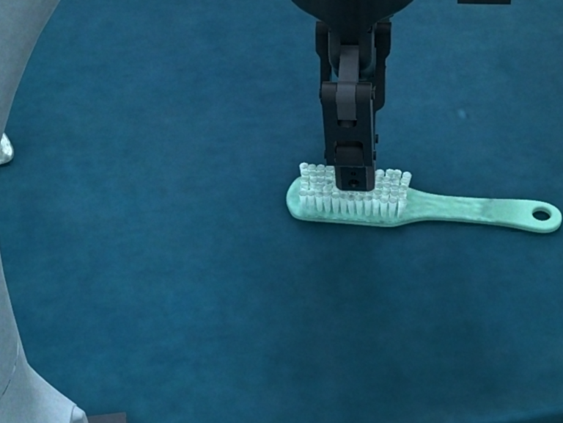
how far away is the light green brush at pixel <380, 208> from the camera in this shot about 76.8 centimeters
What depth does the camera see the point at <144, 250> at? about 76.7 centimeters
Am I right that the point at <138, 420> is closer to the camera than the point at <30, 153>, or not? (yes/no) yes
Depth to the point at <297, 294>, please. about 74.0 centimeters
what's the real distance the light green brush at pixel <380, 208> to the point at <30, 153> about 22.6 centimeters
